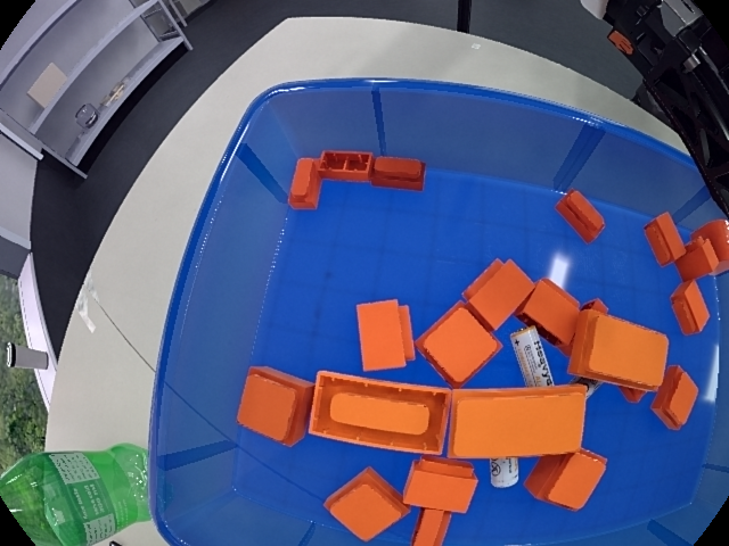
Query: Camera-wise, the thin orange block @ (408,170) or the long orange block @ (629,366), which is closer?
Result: the long orange block
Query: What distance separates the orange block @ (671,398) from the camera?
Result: around 94 mm
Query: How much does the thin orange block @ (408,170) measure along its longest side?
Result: around 31 mm
